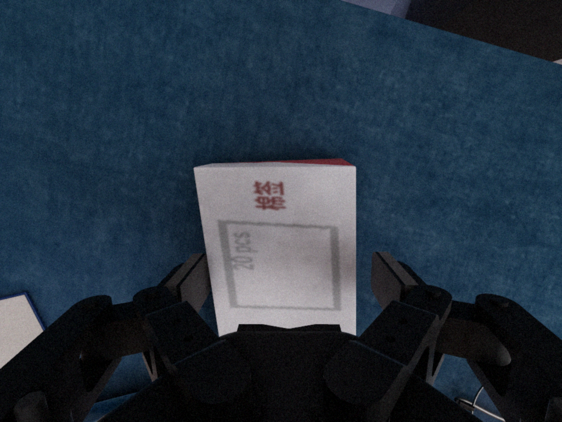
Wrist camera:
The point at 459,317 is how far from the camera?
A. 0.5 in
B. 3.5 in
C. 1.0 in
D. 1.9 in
B
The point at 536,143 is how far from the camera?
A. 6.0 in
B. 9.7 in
A
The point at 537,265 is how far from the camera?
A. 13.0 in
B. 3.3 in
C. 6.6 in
C
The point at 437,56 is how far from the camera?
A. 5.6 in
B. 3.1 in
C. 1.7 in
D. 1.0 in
A
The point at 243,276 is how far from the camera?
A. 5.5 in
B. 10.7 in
A
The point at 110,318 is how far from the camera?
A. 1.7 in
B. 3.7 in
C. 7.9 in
B
